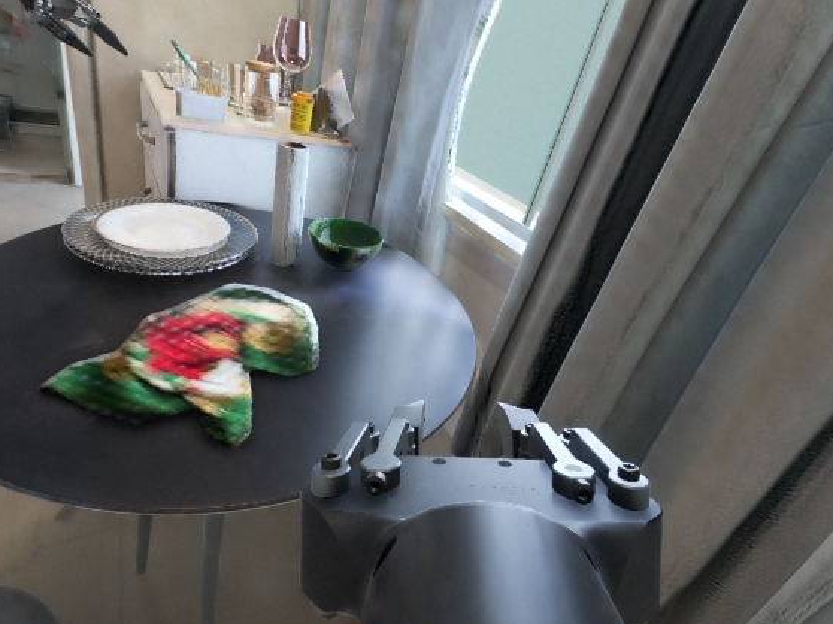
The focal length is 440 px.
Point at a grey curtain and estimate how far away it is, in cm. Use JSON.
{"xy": [432, 106], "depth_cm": 84.5}
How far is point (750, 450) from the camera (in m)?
0.370
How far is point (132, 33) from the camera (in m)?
1.154
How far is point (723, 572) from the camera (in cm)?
41.3
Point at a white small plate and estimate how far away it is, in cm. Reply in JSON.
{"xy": [129, 220], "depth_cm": 71.3}
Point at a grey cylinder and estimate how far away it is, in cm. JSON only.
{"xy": [282, 206], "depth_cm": 70.8}
